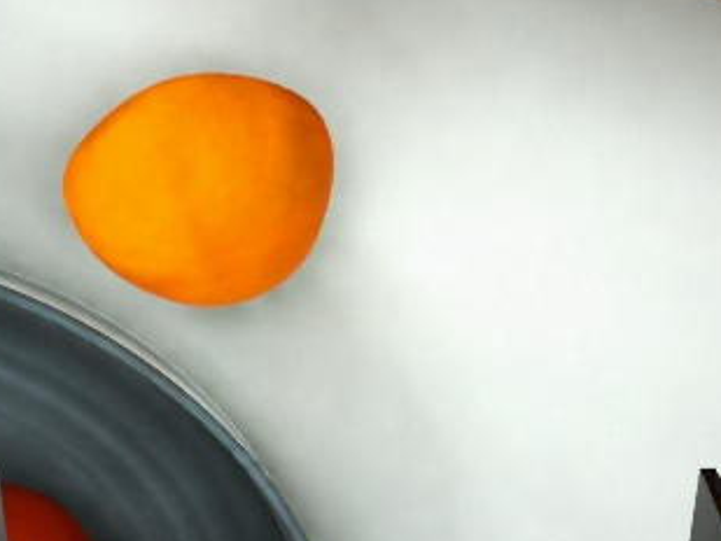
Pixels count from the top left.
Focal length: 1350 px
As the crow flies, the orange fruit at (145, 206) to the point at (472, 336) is 10cm.
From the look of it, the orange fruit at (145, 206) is 27cm from the camera.
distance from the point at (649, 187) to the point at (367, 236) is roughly 7cm
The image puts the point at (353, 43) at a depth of 30cm.
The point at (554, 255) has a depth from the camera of 33cm.
